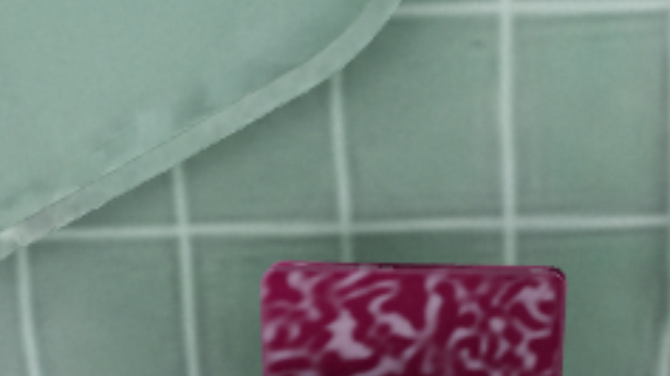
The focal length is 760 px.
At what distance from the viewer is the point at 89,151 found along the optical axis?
18.0 cm

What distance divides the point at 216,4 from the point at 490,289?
0.088m

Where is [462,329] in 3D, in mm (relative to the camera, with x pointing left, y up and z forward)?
(-24, -27, 140)

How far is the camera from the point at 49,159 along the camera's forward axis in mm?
181

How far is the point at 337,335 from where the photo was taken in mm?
142

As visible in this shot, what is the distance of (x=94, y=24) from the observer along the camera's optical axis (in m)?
0.178

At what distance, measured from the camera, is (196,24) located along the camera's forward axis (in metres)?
0.176

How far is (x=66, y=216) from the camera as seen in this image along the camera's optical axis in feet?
0.544

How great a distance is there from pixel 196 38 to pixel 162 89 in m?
0.014

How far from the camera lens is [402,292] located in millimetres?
141

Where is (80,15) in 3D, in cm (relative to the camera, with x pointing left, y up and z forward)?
(5.5, 3.7, 17.9)

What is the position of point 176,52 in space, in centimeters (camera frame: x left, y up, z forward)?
(3.4, 2.9, 17.7)

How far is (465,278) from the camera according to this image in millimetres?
139

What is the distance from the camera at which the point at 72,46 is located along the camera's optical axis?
0.179 metres
